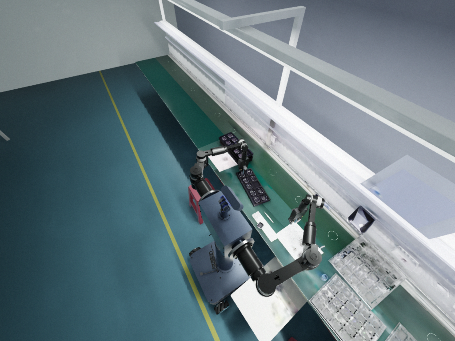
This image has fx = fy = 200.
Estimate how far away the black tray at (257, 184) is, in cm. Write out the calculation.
Physical size ≈ 17.7 cm
Opposite edges: (244, 191), (260, 182)
Apparent size = √((260 - 244)² + (191 - 182)²) = 18 px
Distance = focal length · physical size / apparent size = 200 · 17.7 / 18 = 196.7 cm
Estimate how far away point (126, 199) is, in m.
2.649
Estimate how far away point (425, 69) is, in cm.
152.6
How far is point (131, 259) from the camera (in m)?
2.168
